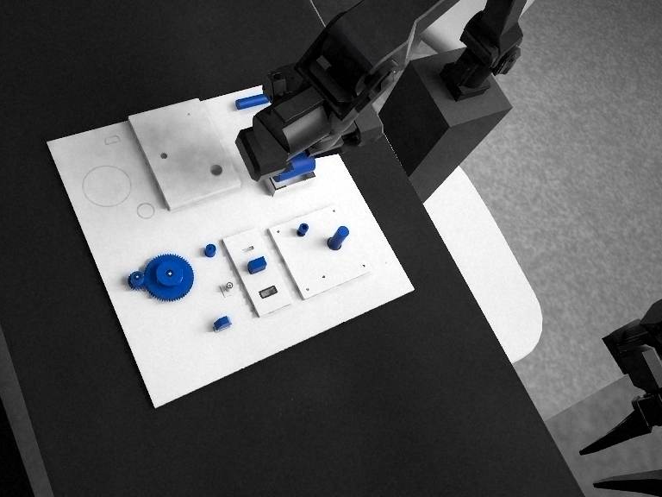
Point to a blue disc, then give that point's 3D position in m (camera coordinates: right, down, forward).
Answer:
[164,283], at (-0.206, 0.043, 0.710)

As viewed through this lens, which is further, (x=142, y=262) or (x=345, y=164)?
(x=345, y=164)

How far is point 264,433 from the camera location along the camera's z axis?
701 mm

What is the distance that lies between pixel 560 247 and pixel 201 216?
5.297 feet

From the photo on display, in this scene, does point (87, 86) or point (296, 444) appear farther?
point (87, 86)

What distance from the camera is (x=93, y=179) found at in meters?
0.76

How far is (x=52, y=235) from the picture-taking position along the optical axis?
2.361 ft

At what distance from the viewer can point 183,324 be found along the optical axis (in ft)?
2.35

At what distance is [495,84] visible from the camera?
3.431 ft

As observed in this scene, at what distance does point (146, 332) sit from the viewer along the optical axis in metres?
0.70

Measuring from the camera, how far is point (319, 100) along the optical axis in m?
0.58

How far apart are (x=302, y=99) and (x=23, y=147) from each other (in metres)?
0.42

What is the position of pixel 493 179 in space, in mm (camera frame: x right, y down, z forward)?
(574, -243, 2106)

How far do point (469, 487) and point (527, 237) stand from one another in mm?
1431

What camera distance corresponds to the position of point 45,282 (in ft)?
2.28

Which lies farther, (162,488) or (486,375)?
(486,375)

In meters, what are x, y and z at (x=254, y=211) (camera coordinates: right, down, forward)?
(-0.106, -0.051, 0.806)

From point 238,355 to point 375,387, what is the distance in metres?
0.18
